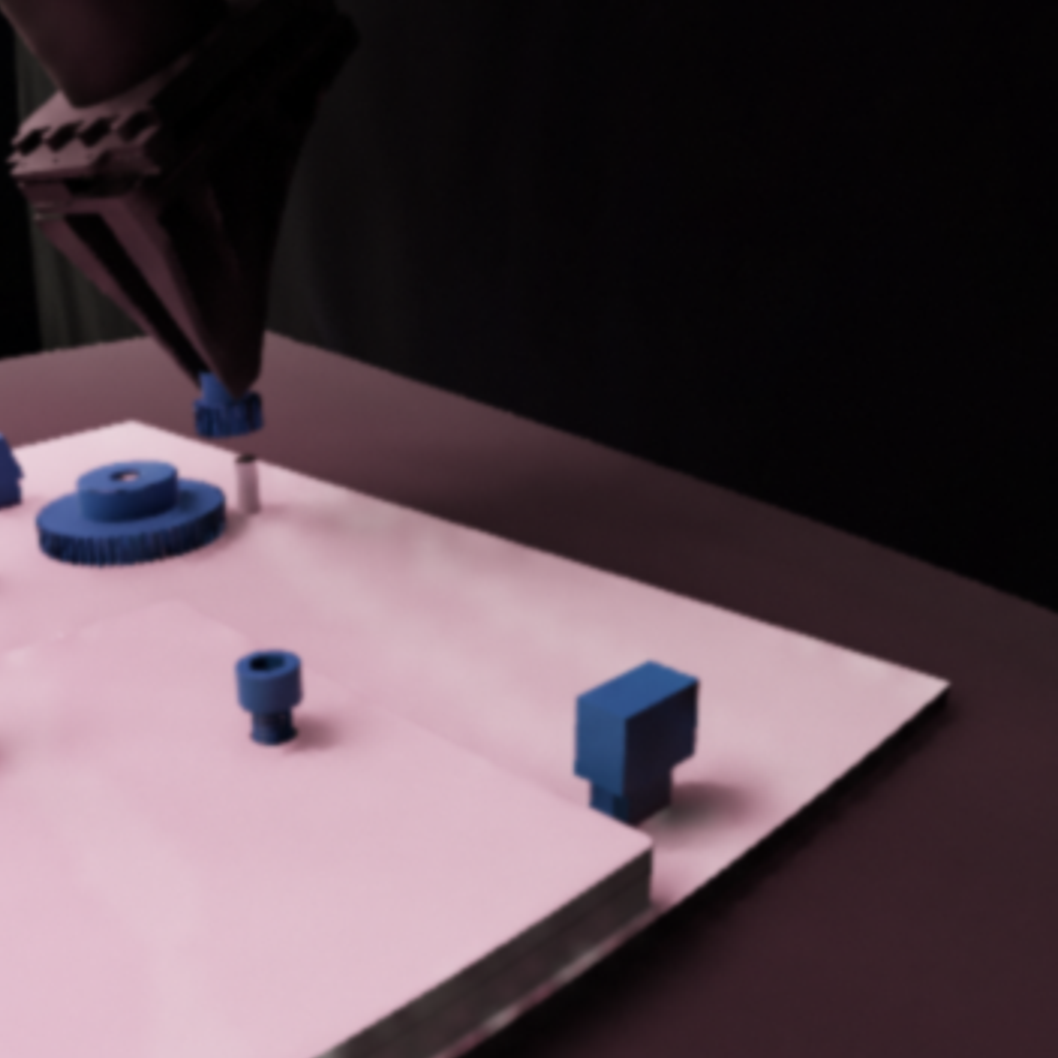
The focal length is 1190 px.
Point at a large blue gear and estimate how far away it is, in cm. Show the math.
Location: (109, 506)
Endpoints: (36, 526), (224, 499)
Size in pixels = √((224 - 36)² + (526 - 499)²) = 190 px
Actual size ≈ 6.1 cm
Depth = focal length × actual size / size in pixels = 1190 × 6.1 / 190 = 38.2 cm
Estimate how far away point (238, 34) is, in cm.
31.1
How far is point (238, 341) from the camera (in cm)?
36.4
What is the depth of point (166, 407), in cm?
58.2
